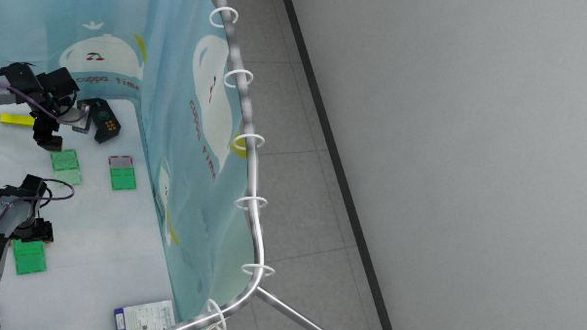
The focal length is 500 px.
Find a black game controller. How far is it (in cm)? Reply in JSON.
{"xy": [110, 125], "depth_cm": 165.0}
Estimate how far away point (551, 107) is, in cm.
166.4
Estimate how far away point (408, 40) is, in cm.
224.0
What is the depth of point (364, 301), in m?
2.73
